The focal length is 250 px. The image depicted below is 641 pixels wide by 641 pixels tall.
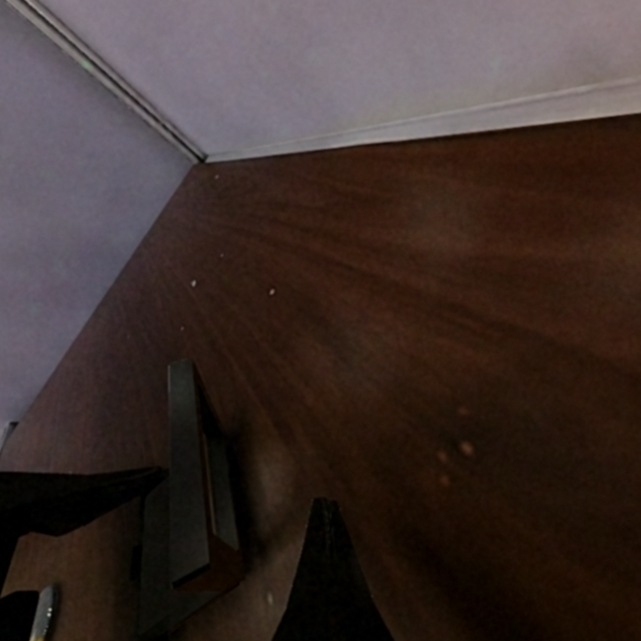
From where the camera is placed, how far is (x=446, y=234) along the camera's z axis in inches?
4.78

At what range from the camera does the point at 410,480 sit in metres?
0.10

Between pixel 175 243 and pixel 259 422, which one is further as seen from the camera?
pixel 175 243

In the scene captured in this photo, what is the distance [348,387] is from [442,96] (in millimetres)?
205

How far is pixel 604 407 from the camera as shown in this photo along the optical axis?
7.5cm

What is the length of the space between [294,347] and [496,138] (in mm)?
154

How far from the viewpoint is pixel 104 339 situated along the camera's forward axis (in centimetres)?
39.0

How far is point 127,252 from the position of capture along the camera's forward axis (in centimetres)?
56.4

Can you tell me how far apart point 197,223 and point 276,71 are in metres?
0.21

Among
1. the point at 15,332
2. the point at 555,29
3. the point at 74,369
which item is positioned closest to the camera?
the point at 555,29

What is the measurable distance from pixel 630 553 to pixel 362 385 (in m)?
0.08

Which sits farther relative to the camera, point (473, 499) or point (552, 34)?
point (552, 34)

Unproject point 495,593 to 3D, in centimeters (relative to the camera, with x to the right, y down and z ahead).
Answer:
(4.8, 7.5, 7.6)

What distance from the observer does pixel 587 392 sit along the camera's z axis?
0.08m

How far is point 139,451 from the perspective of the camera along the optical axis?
0.687ft

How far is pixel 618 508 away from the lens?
0.226 feet

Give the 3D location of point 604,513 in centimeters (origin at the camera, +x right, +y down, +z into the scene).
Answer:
(7.3, 4.9, 7.0)
